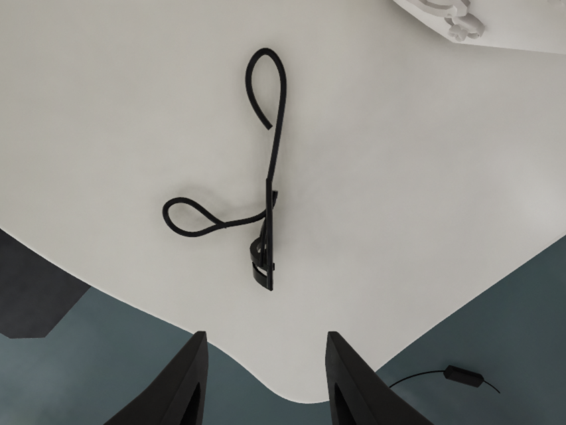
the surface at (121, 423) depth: 65 mm
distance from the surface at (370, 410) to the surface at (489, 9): 105 mm
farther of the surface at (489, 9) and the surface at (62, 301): the surface at (62, 301)
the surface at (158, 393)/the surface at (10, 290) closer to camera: the surface at (158, 393)
